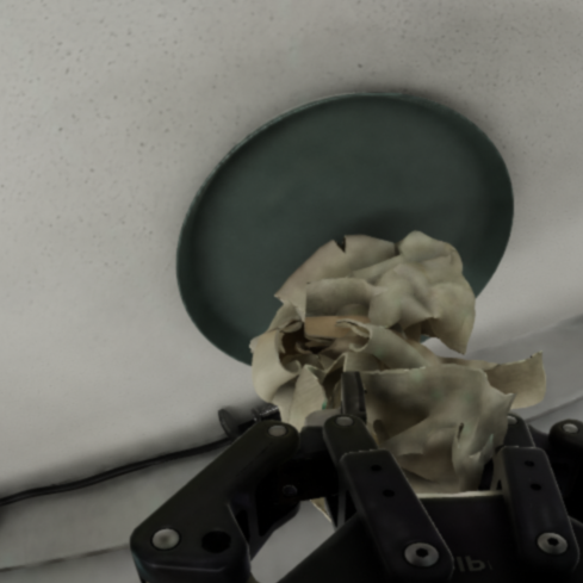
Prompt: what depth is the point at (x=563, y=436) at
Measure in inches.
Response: around 4.3 inches

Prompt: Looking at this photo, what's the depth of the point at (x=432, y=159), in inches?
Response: around 12.1 inches

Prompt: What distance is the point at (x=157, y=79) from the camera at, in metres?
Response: around 0.242 metres

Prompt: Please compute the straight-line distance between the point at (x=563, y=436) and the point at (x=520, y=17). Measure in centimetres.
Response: around 27.0 centimetres

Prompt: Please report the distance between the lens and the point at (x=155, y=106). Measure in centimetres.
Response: around 25.3 centimetres

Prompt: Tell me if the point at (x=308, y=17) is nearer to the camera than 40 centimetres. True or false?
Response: true

